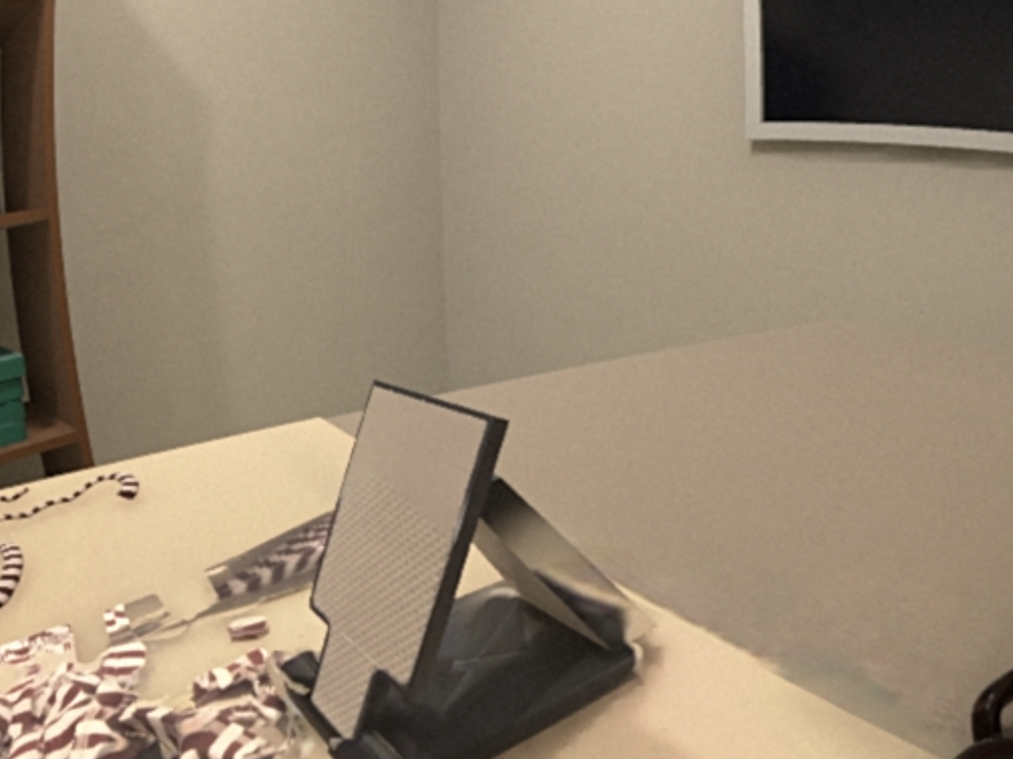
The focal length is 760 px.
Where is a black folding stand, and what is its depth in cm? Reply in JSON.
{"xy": [394, 535], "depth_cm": 21.4}
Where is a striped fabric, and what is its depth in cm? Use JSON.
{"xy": [306, 545], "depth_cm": 36.3}
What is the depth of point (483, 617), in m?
0.29
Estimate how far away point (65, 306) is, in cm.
116.2
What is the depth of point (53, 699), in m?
0.23
